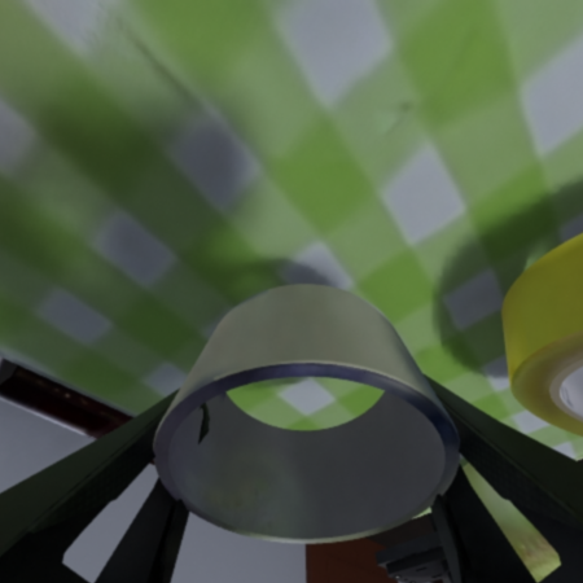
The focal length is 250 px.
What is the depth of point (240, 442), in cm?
10.6
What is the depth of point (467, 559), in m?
0.06
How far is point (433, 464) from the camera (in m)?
0.07
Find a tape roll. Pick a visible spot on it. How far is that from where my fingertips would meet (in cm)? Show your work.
Where the fingertips would meet: pixel (304, 389), depth ~ 9.7 cm
Tape roll: pixel (259, 460), depth ~ 10.6 cm
Forward = object depth - fingertip depth = 10.6 - 9.7 = 0.9 cm
Right of the fingertips ~ -1.9 cm
Down from the fingertips ~ 3.5 cm
Distance = sqrt(forward**2 + right**2 + down**2) = sqrt(0.9**2 + (-1.9)**2 + 3.5**2) = 4.1 cm
